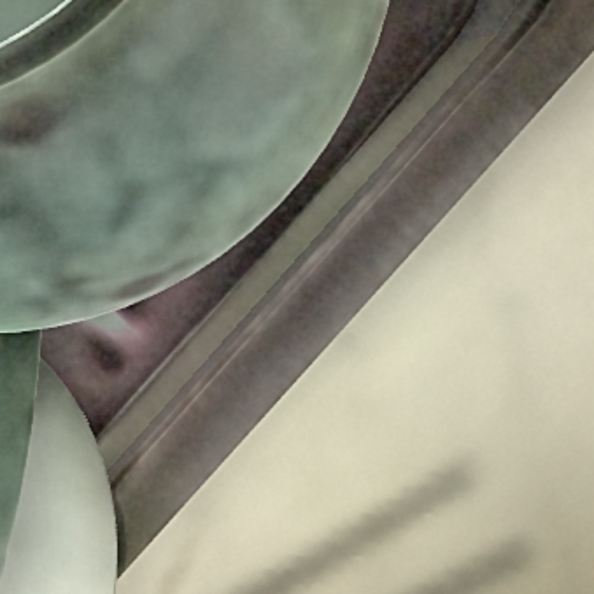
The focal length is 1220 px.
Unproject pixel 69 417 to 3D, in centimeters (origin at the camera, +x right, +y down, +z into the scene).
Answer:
(-4.1, 2.2, 21.8)

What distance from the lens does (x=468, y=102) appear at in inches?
8.48

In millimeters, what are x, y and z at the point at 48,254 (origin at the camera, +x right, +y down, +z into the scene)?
(-34, -6, 165)

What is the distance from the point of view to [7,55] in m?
0.128

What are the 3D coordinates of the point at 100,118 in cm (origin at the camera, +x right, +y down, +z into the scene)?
(-2.4, -2.2, 14.9)

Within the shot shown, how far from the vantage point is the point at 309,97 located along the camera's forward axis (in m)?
0.174

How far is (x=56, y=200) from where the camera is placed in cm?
15.6

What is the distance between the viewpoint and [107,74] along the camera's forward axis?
14.4 cm

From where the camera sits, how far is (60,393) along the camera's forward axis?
0.723 ft

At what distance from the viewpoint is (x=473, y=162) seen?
0.215m

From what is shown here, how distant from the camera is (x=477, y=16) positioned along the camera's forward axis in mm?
244

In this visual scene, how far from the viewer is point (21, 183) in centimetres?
15.2
